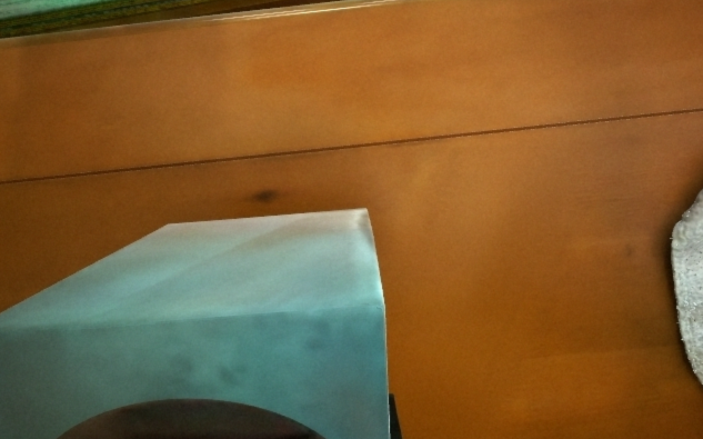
Are the camera and the spot at (168, 109) separated by more than 200 millimeters?
Options: Yes | No

Yes

Which has the lower depth value, the spot at (348, 419) or the spot at (182, 130)?
Options: the spot at (182, 130) | the spot at (348, 419)

the spot at (348, 419)

how far between the spot at (182, 130) and the spot at (332, 371)
Options: 214 millimeters | 995 millimeters | 461 millimeters

214 millimeters

The spot at (495, 76) is how far from the camera?
Options: 123 millimeters | 269 millimeters

269 millimeters

Which sits closer to the camera, the spot at (332, 371) or the spot at (543, 65), in this frame?
Options: the spot at (543, 65) | the spot at (332, 371)

the spot at (332, 371)

In this picture, how far from the camera is the spot at (685, 186)?
Options: 576 millimeters | 2383 millimeters | 283 millimeters | 1171 millimeters

283 millimeters

